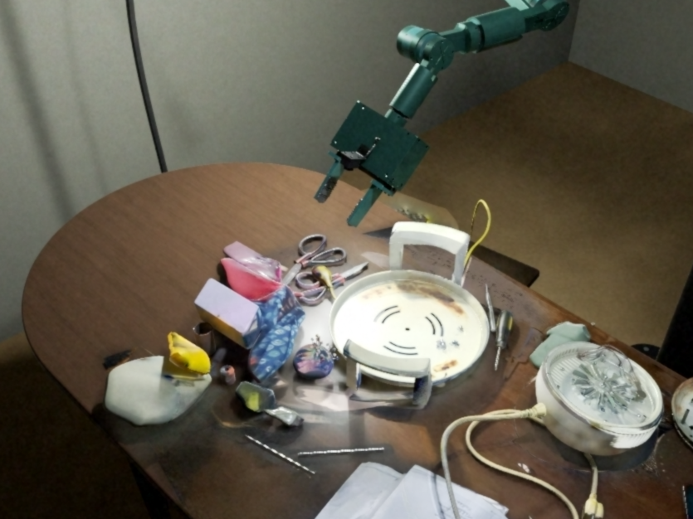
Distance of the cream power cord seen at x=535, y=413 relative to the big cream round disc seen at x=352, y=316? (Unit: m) 0.40 metres
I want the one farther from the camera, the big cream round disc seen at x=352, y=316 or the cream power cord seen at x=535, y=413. the big cream round disc
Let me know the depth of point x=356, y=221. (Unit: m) 1.33 metres
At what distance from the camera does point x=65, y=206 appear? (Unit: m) 2.44 metres
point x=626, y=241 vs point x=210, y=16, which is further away point x=626, y=241
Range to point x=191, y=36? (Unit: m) 2.46 metres
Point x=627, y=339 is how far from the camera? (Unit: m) 2.52 metres
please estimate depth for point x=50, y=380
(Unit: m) 2.39 metres
